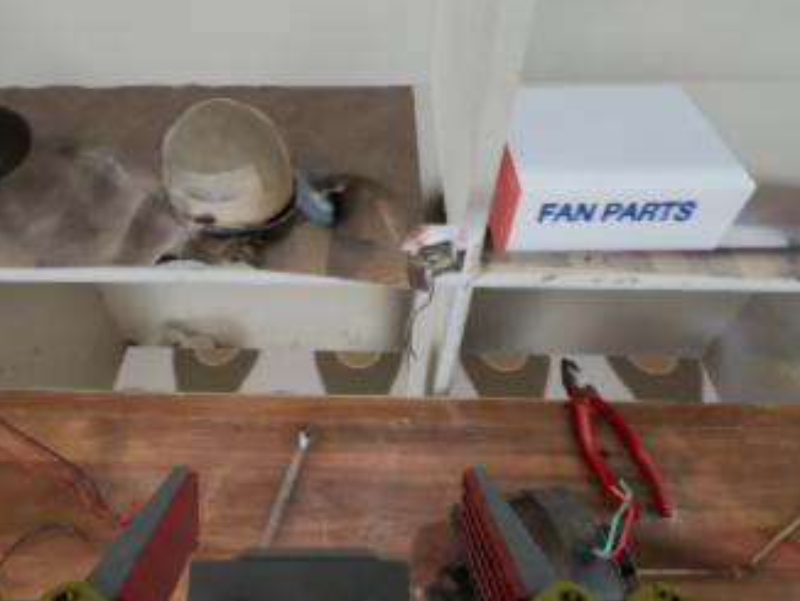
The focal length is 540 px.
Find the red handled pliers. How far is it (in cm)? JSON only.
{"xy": [636, 452], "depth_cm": 54.7}
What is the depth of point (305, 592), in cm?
6.6
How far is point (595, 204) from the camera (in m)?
0.445
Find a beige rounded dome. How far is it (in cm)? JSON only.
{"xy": [212, 143], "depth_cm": 44.2}
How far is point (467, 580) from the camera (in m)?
0.411
